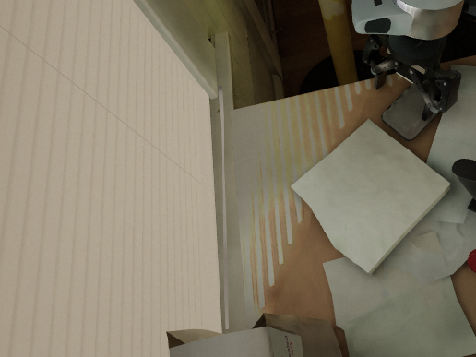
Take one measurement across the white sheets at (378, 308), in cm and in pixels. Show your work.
Actual span: about 16.5 cm
Opposite edges: (333, 308), (462, 308)
Apparent span = 462 - 333 = 129 px
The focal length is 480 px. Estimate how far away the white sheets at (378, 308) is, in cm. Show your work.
Depth = focal length * actual span / apparent span = 480 * 16.5 / 129 = 61.4 cm
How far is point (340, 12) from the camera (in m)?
1.178
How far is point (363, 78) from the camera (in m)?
1.558
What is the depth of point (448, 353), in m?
0.605
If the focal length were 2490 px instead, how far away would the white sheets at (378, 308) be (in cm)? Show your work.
Depth = focal length * actual span / apparent span = 2490 * 16.5 / 129 = 318.5 cm
